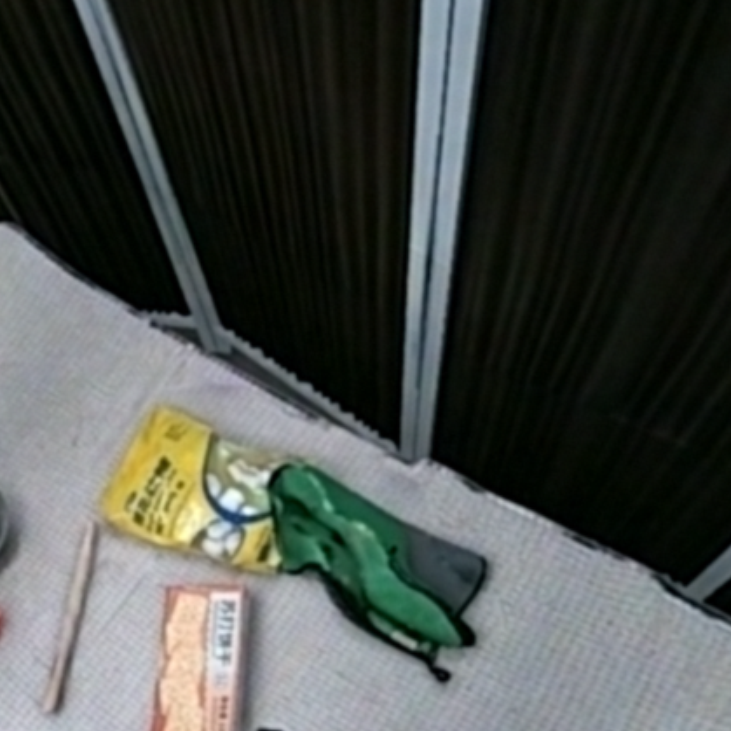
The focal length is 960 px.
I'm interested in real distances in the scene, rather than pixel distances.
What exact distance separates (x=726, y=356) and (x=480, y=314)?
29.9 centimetres

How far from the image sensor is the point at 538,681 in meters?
1.116

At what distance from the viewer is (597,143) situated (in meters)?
0.956

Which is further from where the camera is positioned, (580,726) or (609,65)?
(580,726)

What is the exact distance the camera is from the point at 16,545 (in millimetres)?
1180

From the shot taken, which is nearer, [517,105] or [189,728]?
[517,105]

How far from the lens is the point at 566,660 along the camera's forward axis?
1.127 m

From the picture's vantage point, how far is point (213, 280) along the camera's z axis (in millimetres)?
1817

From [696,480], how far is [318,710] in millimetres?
650

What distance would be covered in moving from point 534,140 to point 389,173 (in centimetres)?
21.8

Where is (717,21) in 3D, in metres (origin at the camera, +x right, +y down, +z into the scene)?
(0.263, -0.263, 0.805)

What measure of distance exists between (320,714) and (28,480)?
0.481 meters

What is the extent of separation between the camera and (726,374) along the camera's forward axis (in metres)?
1.186

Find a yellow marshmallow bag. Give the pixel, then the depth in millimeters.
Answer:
[189, 498], 1155 millimeters

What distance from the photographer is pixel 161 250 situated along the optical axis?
179.0 cm

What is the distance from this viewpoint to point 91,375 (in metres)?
1.291

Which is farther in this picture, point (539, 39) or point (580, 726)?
point (580, 726)

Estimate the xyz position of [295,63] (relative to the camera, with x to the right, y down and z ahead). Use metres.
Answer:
(-0.085, -0.340, 1.097)
